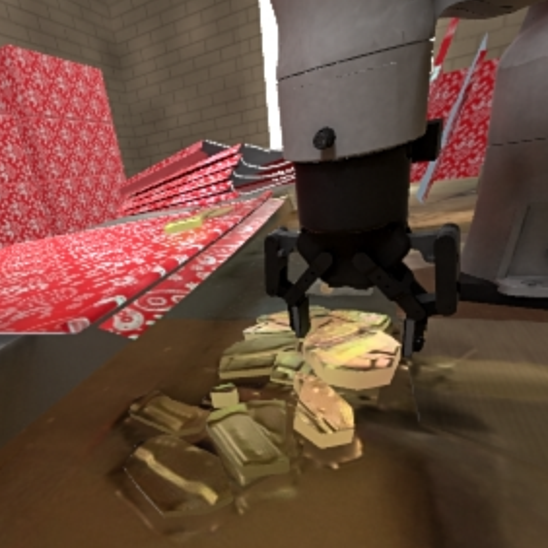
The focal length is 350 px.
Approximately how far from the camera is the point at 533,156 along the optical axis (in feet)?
1.34

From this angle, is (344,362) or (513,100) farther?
(513,100)

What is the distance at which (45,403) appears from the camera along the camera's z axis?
0.26m

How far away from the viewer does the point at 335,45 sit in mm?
208

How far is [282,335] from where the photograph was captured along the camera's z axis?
36.5cm

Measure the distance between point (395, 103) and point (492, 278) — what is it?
287 millimetres

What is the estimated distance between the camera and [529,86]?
40.3 centimetres

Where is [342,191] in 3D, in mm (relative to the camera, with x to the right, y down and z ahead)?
(38, -46, 242)

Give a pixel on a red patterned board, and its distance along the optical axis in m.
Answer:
(88, 292), 0.309 m

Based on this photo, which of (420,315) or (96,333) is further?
(96,333)

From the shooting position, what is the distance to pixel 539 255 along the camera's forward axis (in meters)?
0.41

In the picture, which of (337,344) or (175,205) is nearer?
(337,344)

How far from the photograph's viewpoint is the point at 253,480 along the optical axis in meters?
0.20

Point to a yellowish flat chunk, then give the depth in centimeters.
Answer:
[350,344], 31.8 centimeters

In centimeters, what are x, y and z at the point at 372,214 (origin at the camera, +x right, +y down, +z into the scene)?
(5.8, -3.2, 24.7)

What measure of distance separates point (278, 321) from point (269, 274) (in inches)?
3.56

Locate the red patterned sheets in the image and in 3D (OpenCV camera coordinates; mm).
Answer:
(197, 197), at (-293, -253, 1284)

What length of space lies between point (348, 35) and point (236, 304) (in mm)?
359

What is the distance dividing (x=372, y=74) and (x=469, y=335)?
0.26 metres

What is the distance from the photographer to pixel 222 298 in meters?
0.54
